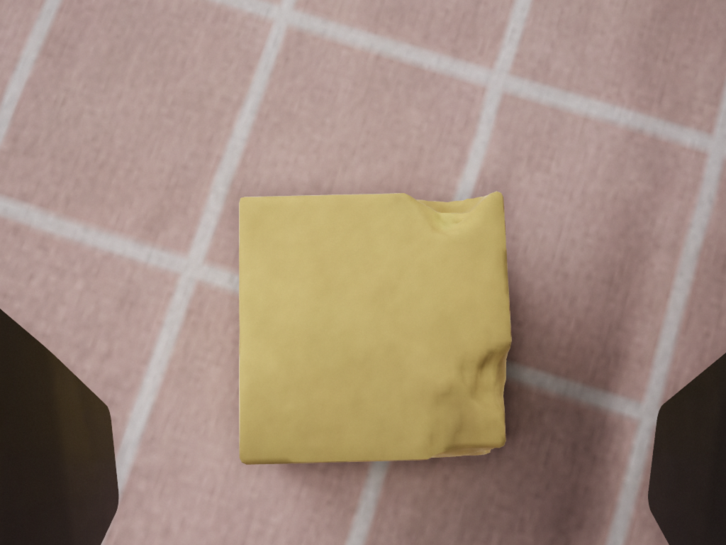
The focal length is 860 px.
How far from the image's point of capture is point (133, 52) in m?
0.150

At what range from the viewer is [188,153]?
0.147 meters

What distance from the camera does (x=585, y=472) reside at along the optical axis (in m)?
0.138

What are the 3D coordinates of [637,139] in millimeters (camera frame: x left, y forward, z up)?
(-47, 147, 23)

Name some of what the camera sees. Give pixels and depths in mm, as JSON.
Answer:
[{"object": "yellow cube", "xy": [395, 372], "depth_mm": 105}]

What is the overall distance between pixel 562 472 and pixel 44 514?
0.089 m

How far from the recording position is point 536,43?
150 mm

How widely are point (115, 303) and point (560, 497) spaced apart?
3.09 inches

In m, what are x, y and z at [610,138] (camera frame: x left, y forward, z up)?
(-0.042, 0.147, 0.023)

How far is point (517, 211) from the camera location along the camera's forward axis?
14.5 centimetres

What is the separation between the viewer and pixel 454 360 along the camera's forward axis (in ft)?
0.346

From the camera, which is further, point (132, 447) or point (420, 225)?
point (132, 447)

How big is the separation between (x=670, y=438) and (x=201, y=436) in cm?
7.9

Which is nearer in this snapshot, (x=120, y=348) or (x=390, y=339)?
(x=390, y=339)

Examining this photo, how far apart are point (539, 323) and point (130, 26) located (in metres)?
0.087

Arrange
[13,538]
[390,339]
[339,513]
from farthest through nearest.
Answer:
[339,513], [390,339], [13,538]

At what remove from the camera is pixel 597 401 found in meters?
0.140

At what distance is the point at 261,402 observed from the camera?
105 millimetres
